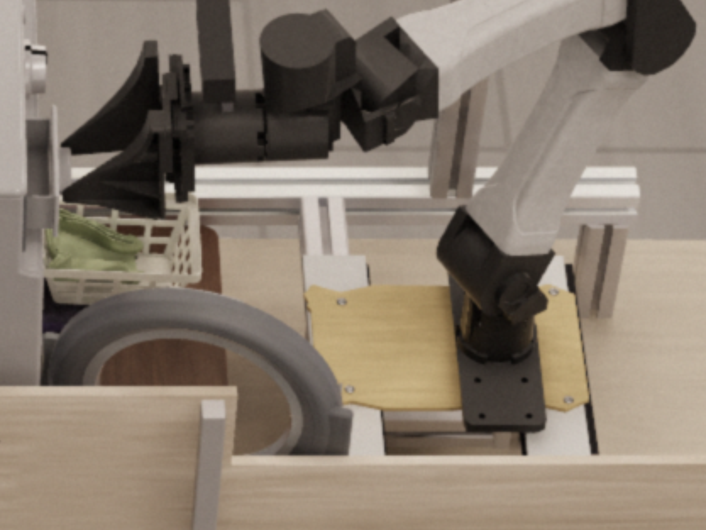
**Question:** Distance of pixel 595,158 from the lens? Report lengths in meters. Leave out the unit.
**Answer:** 5.08

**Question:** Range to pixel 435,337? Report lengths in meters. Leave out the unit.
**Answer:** 3.61

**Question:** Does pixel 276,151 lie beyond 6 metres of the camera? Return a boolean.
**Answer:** False

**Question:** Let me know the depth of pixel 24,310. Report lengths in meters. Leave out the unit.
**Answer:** 3.26

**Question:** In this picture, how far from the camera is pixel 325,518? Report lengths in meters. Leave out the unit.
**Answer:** 3.42

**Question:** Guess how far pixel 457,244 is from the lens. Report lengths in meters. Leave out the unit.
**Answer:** 3.50

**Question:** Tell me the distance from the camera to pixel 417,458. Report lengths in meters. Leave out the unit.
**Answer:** 3.38

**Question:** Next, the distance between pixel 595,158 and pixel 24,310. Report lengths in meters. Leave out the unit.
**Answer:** 1.90

